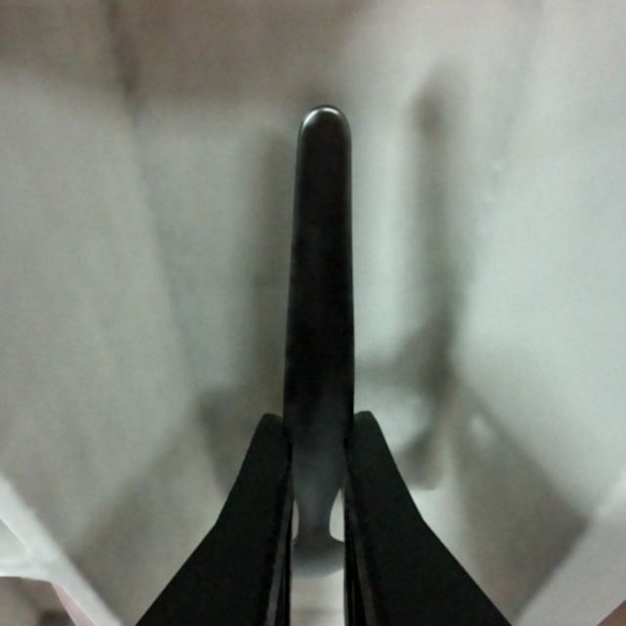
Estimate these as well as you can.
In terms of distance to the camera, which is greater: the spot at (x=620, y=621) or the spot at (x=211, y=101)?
spot at (x=620, y=621)

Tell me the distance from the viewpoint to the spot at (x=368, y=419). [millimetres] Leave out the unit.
125

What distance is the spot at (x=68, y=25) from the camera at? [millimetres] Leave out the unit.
82

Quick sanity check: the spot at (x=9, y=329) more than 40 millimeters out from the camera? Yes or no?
yes

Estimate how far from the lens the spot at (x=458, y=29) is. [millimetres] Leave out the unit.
92

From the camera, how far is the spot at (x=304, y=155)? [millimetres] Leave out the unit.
86

